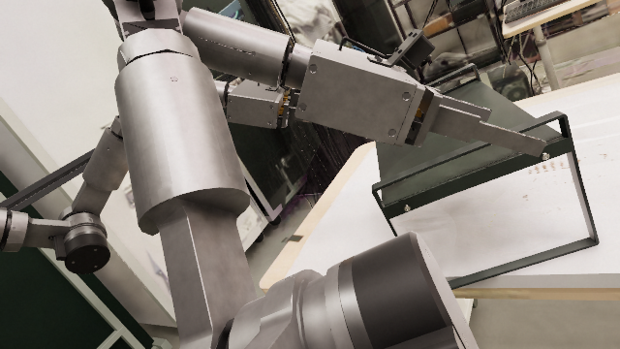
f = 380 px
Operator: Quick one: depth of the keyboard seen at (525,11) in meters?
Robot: 1.587 meters
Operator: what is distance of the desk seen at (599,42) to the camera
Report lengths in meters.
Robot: 1.750 meters
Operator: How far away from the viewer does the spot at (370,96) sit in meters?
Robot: 0.244 meters
